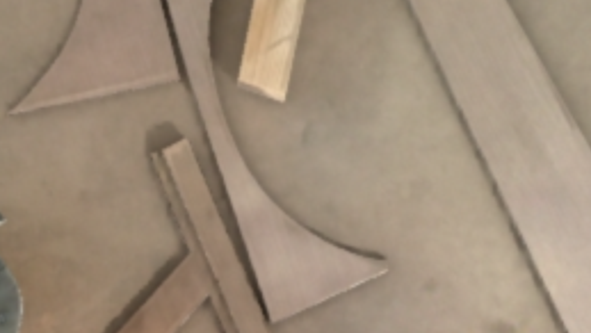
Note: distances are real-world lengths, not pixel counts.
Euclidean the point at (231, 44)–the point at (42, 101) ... 24 cm
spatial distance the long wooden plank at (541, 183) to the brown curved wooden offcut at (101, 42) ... 56 cm
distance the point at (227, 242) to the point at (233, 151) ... 12 cm
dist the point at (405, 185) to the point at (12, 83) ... 49 cm
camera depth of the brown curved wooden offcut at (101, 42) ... 480 cm
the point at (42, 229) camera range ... 475 cm
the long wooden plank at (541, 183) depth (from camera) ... 478 cm
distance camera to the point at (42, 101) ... 478 cm
